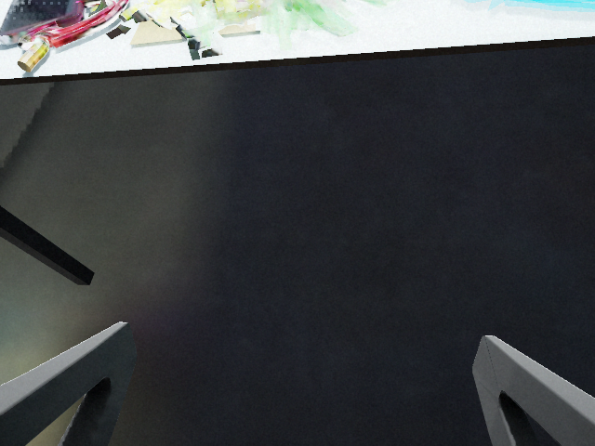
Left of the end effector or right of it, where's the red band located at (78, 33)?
left
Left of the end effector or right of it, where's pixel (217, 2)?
left
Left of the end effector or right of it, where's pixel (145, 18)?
left
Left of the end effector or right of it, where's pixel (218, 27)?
left
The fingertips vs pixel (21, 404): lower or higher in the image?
higher
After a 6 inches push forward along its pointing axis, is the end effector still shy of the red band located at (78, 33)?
yes
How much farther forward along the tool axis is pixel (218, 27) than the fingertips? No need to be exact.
29 centimetres
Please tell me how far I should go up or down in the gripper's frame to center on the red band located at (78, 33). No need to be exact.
8 centimetres up
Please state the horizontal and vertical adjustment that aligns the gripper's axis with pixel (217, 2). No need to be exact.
9 centimetres left; 10 centimetres up
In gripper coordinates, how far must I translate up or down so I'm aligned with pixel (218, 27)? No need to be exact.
8 centimetres up
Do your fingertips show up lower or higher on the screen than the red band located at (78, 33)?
lower
